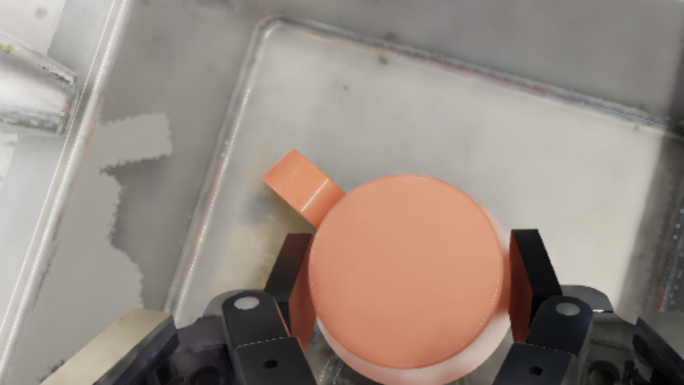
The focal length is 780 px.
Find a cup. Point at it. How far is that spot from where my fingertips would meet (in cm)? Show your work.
Where the fingertips would meet: at (412, 267), depth ≈ 20.6 cm
Cup: at (372, 275), depth ≈ 18.0 cm
Forward = object depth − fingertip depth = 18.0 − 20.6 = -2.6 cm
Right of the fingertips ≈ -0.8 cm
Down from the fingertips ≈ 0.0 cm
Distance = √(forward² + right² + down²) = √((-2.6)² + (-0.8)² + 0.0²) = 2.7 cm
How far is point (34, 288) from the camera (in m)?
0.172
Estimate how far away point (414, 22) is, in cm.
22.6
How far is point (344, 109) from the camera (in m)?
0.246
